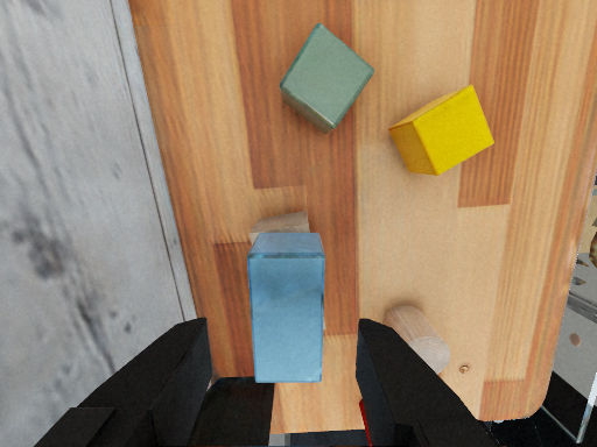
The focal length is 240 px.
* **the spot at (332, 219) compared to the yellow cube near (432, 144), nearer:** The yellow cube near (432, 144).
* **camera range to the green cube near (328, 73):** 0.10 m.
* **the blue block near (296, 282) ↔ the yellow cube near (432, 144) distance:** 0.08 m.
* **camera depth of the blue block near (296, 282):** 0.09 m.
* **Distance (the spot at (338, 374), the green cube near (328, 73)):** 0.19 m.
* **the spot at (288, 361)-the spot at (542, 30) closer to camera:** The spot at (288, 361).
